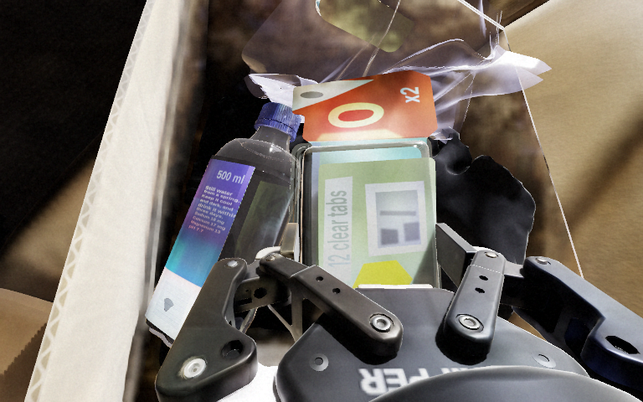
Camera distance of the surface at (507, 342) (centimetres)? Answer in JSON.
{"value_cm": 7.3}
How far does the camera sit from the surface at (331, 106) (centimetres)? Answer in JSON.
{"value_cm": 19.0}
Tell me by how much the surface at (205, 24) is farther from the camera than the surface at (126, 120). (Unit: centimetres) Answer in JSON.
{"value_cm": 16.4}
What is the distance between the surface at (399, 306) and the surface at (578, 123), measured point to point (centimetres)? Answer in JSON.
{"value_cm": 34.8}
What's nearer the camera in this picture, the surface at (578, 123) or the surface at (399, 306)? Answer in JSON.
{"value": "surface at (399, 306)"}
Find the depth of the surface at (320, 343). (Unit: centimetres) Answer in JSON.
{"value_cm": 7.2}
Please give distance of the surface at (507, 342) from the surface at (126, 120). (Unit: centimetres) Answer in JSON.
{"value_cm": 15.4}
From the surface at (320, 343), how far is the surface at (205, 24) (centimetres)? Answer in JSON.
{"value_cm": 32.1}
